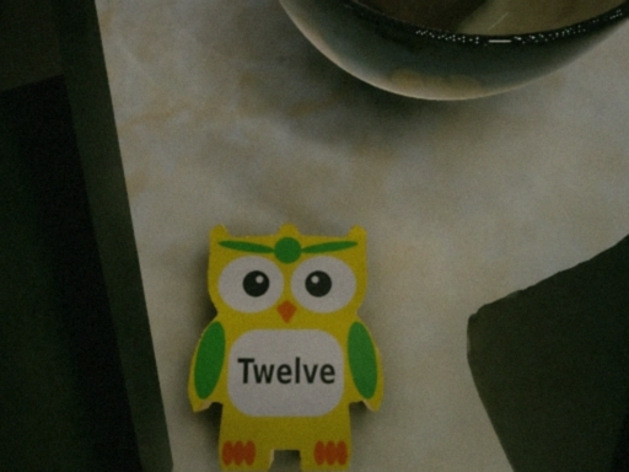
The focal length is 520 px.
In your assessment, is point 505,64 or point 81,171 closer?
point 81,171

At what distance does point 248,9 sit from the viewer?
20.2cm

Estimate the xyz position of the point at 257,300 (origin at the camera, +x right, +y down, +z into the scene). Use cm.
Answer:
(-1.7, 1.9, 15.3)

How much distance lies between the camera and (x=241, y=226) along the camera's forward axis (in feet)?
0.585

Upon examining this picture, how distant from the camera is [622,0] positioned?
143 millimetres

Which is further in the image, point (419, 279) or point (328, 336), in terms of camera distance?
point (419, 279)

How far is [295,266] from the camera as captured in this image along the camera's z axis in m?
0.156

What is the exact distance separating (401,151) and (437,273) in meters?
0.046

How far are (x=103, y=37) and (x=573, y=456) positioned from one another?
0.201 metres

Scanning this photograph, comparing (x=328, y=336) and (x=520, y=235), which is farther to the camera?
(x=520, y=235)

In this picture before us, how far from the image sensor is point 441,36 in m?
0.119

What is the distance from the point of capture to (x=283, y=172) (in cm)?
18.4

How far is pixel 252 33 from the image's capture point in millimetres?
199

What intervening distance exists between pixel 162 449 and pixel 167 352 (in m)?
0.141

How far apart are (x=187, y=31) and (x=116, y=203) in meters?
0.194

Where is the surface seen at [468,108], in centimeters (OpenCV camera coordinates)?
(5.7, -4.7, 19.1)

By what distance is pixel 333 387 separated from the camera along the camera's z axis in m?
0.147

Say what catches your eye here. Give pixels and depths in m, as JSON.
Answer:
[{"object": "yellow owl block", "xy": [302, 376], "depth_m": 0.148}]
